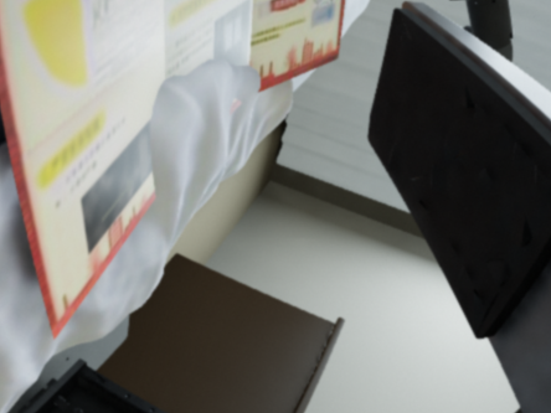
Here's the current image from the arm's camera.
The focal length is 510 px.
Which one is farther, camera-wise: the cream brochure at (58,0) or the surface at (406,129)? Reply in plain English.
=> The cream brochure at (58,0), I'd say.
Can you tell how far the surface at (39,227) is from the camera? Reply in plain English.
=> It's 128 mm away.
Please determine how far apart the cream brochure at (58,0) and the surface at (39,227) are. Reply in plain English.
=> Around 61 mm, point to point.
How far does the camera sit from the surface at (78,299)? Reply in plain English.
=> Its depth is about 165 mm.
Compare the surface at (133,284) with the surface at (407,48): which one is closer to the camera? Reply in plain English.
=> The nearer one is the surface at (407,48).
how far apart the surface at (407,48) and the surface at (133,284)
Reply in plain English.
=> Roughly 187 mm in a straight line.
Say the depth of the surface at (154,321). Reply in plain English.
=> Its depth is about 1761 mm.
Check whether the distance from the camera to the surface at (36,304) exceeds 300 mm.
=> No.
